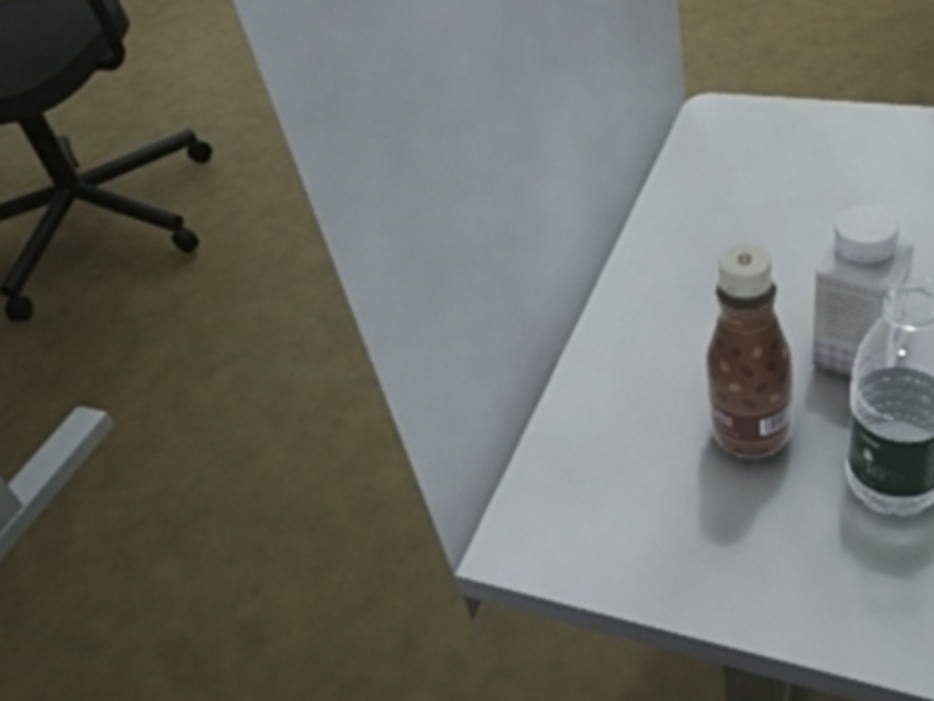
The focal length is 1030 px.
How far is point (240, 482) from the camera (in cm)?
177.2
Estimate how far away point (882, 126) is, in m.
0.985
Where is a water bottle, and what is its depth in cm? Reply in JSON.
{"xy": [888, 420], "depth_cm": 60.5}
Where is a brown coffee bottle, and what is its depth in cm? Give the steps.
Location: (765, 365)
Edge pixels: (705, 366), (792, 366)
Size in pixels = 792 − 705 = 87 px
Real size ≈ 5.6 cm
Distance = focal length × real size / size in pixels = 1030 × 5.6 / 87 = 66.3 cm
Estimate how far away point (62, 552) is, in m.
1.717
